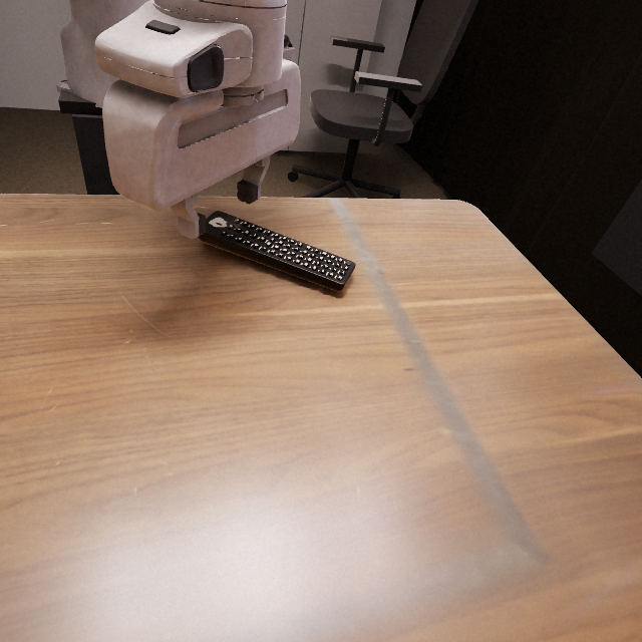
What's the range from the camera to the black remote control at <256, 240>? 468 mm
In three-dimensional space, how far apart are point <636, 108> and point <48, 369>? 1999 mm
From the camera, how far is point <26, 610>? 229 mm
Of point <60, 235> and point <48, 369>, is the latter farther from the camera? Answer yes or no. No
